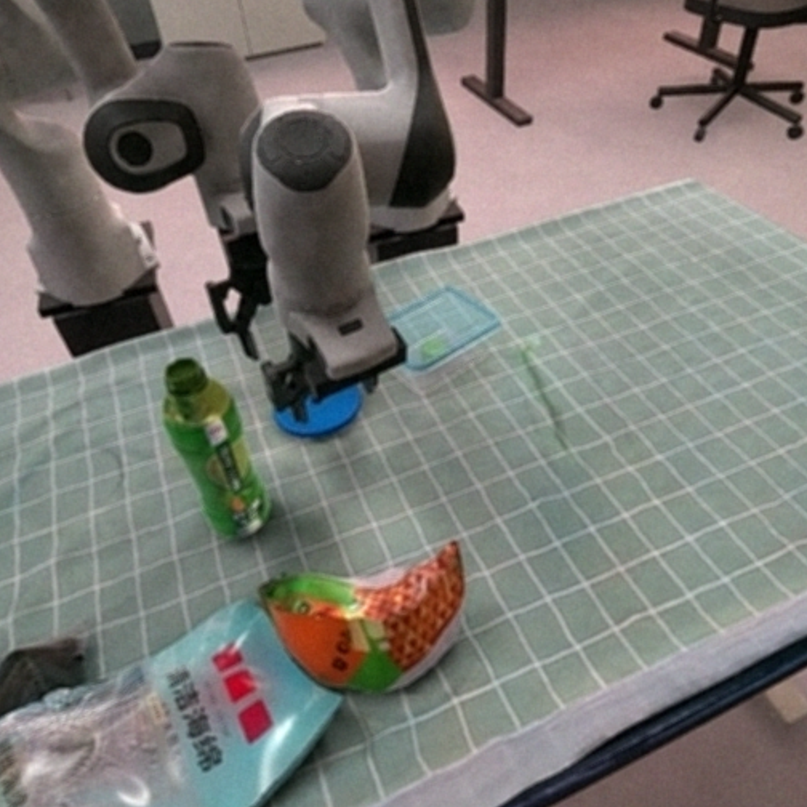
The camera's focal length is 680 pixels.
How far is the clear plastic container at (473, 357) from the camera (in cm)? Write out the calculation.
Real size ~ 11.6 cm
Opposite edges: (403, 382), (488, 353)
Size in pixels = sqrt((488 - 403)**2 + (382 - 353)**2) = 90 px
Distance = focal length * real size / size in pixels = 680 * 11.6 / 90 = 87.6 cm
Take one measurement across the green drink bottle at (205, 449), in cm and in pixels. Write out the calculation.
Real size ~ 5.9 cm
Opposite edges: (180, 460), (243, 433)
Size in pixels = sqrt((243 - 180)**2 + (460 - 433)**2) = 69 px
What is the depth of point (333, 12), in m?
0.910
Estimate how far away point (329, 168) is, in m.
0.474
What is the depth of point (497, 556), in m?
0.661
